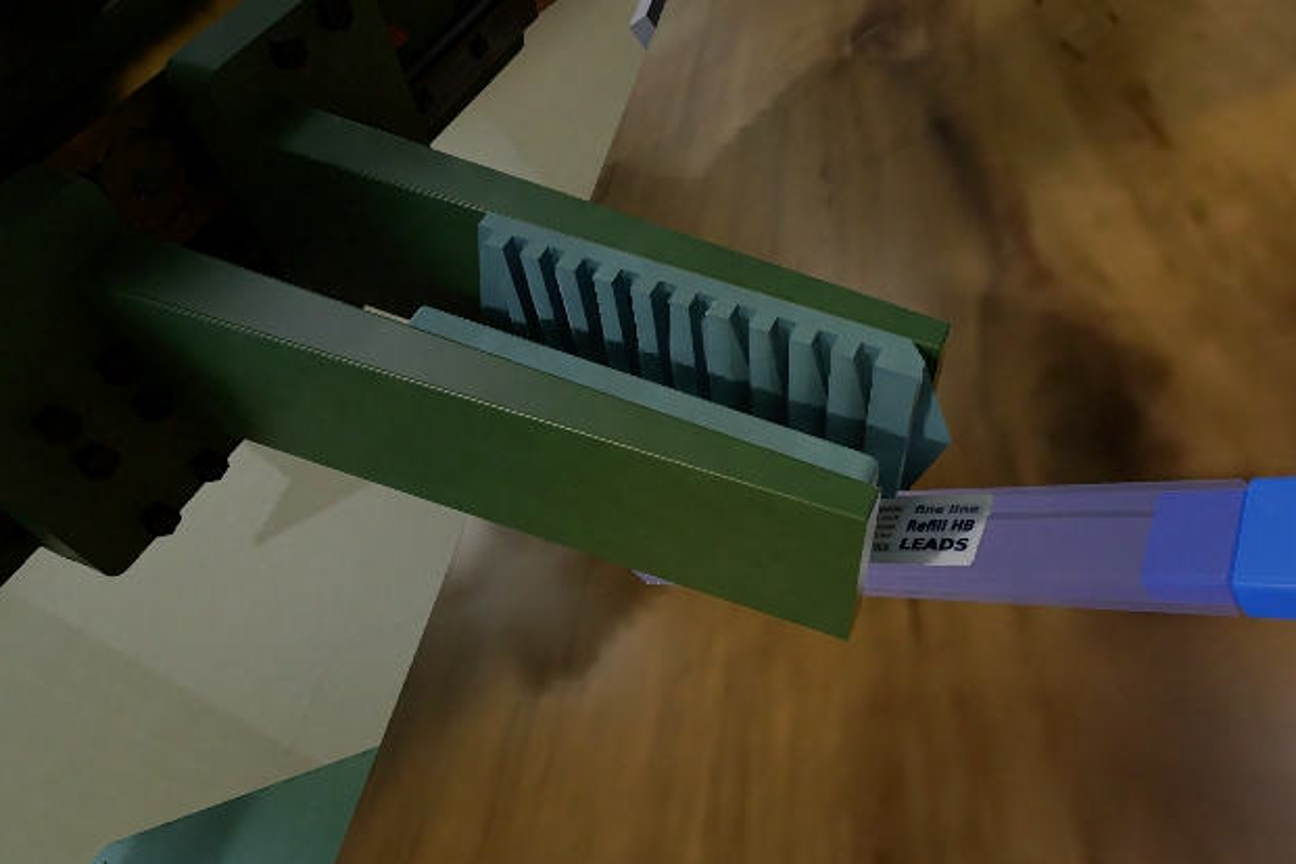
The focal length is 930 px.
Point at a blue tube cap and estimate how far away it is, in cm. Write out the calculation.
Pixel: (1278, 524)
Endpoints: (1276, 617), (1290, 478)
Size in the image = √((1290 - 1276)² + (617 - 478)²) = 140 px
Physical size ≈ 1.1 cm
Distance from the camera = focal length × physical size / size in the image = 930 × 1.1 / 140 = 7.3 cm
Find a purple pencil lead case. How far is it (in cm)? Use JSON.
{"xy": [1119, 566], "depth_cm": 7.6}
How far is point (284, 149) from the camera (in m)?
0.098
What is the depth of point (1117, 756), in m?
0.098
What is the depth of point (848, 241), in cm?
20.8
